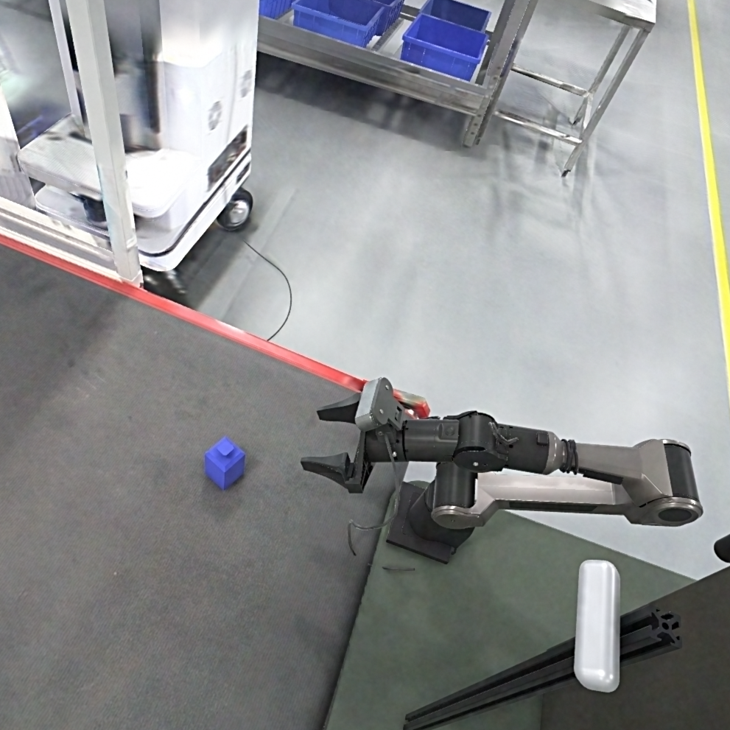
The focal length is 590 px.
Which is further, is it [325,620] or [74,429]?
[74,429]

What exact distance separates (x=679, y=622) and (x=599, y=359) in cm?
225.6

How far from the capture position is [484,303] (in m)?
2.544

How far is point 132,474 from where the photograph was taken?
37.17 inches

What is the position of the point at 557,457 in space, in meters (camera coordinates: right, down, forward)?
(0.240, 0.116, 0.755)

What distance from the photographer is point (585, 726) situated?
0.738m

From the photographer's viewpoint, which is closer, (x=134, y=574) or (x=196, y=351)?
(x=134, y=574)

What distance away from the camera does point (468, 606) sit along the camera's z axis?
938 mm

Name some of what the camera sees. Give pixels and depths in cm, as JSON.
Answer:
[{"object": "blue bottle shaped block", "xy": [228, 462], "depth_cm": 91.0}]

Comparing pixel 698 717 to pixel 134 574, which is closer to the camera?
pixel 698 717

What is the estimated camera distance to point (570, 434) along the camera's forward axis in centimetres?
222.2

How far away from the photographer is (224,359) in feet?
3.653

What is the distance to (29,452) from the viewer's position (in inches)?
36.54

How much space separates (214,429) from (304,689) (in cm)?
43.5

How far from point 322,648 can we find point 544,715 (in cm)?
32.4

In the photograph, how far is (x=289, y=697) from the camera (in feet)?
2.649

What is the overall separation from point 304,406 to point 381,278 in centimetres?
150.0

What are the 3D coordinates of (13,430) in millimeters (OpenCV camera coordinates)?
(-579, 108, 944)
